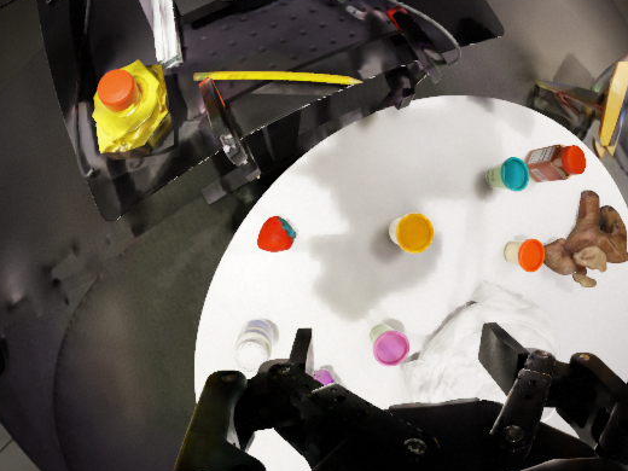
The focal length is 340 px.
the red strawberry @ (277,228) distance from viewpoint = 0.399 metres
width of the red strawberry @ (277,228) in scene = 0.043 metres
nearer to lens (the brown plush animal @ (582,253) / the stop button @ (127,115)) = The stop button
